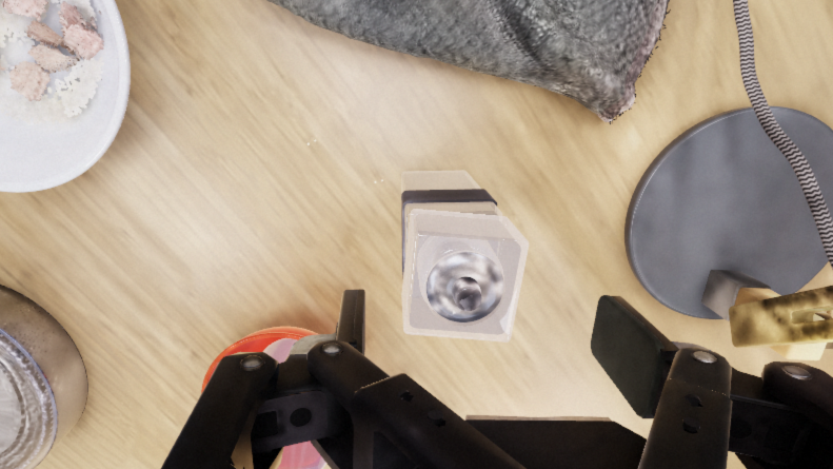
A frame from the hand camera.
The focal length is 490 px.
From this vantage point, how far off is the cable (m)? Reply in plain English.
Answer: 0.252 metres or so.
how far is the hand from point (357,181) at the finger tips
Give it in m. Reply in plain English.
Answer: About 0.179 metres.
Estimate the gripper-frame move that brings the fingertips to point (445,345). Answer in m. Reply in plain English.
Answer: The TCP reaches point (445,345) after a tool-frame translation of 0.014 metres to the right, 0.116 metres down and 0.169 metres forward.
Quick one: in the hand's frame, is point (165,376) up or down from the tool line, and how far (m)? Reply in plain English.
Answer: The up/down move of the end effector in its own frame that lines it up with point (165,376) is 0.145 metres down.
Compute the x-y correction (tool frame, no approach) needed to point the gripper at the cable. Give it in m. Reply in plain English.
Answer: Move 0.182 metres to the right and 0.033 metres up to align with the cable.
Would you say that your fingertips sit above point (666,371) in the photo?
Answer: Yes.
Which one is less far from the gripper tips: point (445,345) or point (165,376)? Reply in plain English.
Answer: The nearer one: point (445,345).
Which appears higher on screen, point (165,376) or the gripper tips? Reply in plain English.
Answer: In the photo, the gripper tips appear higher than point (165,376).
